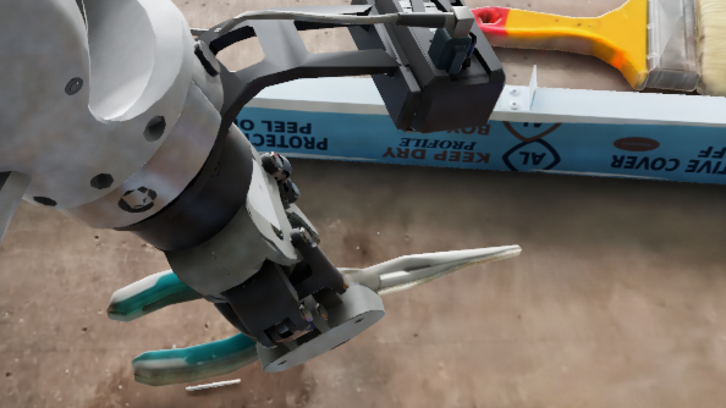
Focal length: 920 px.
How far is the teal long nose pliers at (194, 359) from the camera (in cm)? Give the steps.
True size ≈ 1.7 cm
Edge pixels: (192, 345), (199, 380)
Size in pixels = √((199 - 192)² + (380 - 345)²) = 36 px
Distance = focal length · true size / size in pixels = 920 · 1.7 / 36 = 43.4 cm
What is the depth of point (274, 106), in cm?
59.8
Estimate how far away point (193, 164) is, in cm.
30.0
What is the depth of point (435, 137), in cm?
60.2
